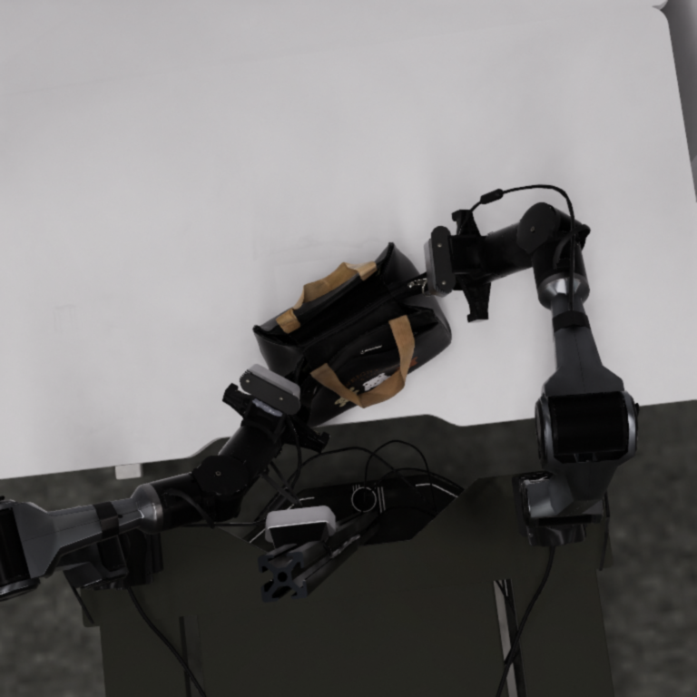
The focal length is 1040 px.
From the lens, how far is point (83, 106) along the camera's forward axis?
1.64 meters

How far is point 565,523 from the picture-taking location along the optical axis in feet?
4.33

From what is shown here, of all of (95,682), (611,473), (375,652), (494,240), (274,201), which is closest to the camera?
(611,473)

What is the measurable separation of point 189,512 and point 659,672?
1389 millimetres

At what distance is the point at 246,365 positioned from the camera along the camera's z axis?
5.139 feet

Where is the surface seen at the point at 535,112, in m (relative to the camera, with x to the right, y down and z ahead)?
(0.282, -0.357, 1.578)

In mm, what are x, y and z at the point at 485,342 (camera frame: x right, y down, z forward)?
(203, -9, 1541)

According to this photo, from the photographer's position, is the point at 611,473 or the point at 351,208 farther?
the point at 351,208

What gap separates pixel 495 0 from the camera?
1605mm

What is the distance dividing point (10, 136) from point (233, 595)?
792 mm

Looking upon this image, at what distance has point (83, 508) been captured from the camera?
44.18 inches

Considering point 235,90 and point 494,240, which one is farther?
point 235,90

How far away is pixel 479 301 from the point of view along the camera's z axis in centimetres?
132.1

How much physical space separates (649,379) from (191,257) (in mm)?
706

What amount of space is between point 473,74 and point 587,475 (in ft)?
2.48

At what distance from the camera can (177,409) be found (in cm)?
156.6

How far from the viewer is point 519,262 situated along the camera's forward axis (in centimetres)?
124.0
